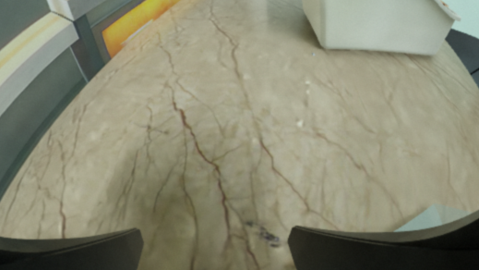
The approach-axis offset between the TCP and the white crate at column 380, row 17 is 18.1 centimetres.
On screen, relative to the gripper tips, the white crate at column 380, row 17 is higher.
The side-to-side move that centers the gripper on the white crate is 22.9 centimetres to the right.
